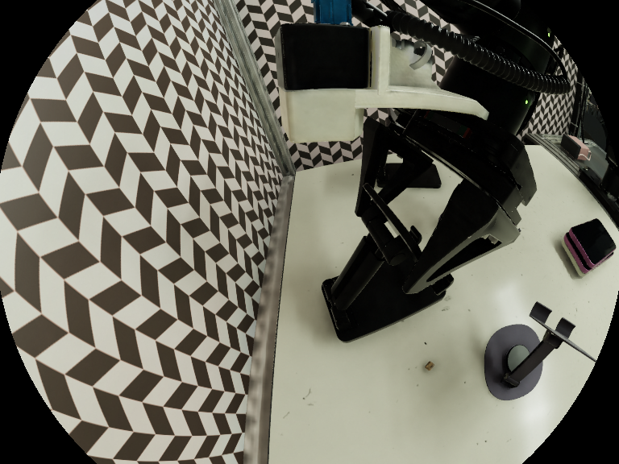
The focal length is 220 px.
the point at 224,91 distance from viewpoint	270 mm
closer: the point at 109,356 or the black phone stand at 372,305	the point at 109,356
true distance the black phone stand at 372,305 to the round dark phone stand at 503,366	163 mm
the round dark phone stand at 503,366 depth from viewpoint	124 mm
